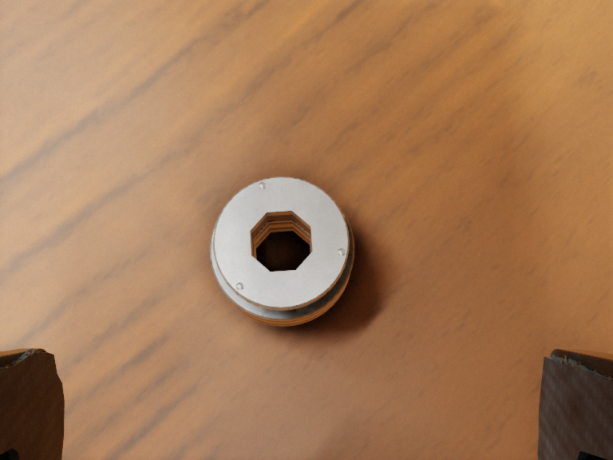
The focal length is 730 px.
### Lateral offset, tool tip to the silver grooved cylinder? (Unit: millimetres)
right by 4 millimetres

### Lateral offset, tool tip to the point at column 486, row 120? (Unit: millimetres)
right by 39 millimetres

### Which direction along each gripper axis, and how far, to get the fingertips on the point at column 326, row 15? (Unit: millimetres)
right by 5 millimetres, then up by 42 millimetres, then forward by 87 millimetres

